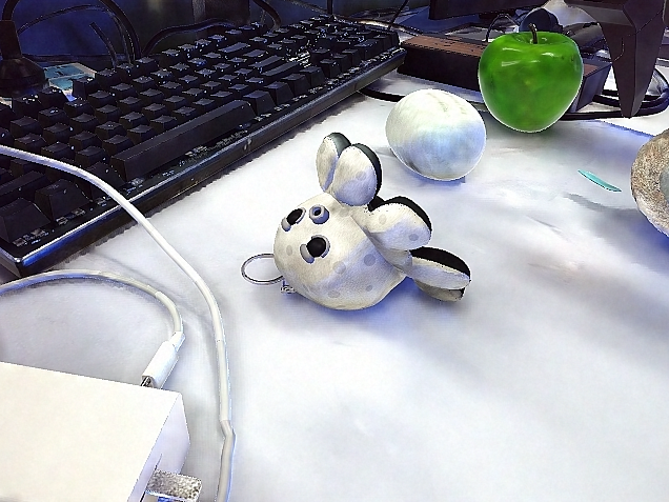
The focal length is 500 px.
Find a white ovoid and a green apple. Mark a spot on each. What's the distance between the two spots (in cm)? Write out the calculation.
White ovoid: at (446, 139), depth ~ 31.3 cm
Green apple: at (547, 71), depth ~ 37.1 cm
Offset across the image ~ 11.3 cm
Depth offset = 37.1 - 31.3 = 5.8 cm
Total distance = sqrt(offset across the image**2 + depth offset**2) = sqrt(11.3**2 + 5.8**2) = 12.7 cm
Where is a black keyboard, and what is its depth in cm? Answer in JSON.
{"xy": [138, 135], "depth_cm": 30.8}
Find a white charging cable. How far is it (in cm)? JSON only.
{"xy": [221, 357], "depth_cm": 19.6}
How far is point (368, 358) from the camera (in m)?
0.21
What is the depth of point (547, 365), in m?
0.20
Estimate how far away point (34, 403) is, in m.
0.15
